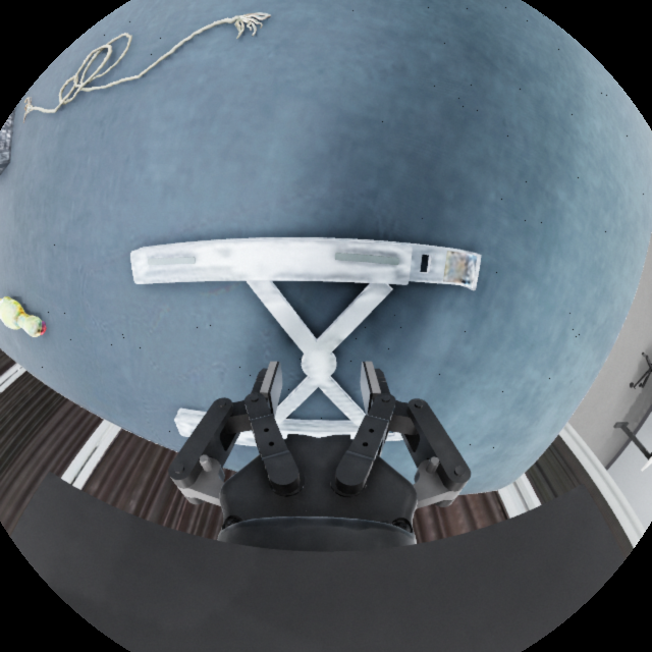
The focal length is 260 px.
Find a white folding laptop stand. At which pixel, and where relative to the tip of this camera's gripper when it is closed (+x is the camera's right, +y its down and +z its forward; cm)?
(446, 269), offset (9.6, -7.7, -0.1)

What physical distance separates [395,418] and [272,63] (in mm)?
258

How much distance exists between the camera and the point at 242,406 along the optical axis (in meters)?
0.141

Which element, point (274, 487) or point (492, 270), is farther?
point (492, 270)

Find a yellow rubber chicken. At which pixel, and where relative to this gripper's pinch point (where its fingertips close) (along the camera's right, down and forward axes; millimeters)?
(39, 329), offset (-369, -30, 9)

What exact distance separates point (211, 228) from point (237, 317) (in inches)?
2.91

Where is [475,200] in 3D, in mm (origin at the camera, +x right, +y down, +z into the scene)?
(117, -98, 165)

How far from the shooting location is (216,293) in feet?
0.642

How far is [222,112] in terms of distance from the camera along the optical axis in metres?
0.137

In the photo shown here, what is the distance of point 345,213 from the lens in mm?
173

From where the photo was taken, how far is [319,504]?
0.085 m

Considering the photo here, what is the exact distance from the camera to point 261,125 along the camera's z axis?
5.68 inches

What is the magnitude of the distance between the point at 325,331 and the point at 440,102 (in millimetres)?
207

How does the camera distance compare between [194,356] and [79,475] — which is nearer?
[194,356]

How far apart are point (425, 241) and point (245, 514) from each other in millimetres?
200

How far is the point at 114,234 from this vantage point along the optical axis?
170 mm

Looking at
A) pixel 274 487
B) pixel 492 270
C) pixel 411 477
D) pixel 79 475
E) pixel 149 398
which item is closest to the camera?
pixel 274 487

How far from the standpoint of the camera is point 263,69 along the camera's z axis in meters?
0.123

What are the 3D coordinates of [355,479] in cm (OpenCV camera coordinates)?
(1.1, 5.8, 8.8)
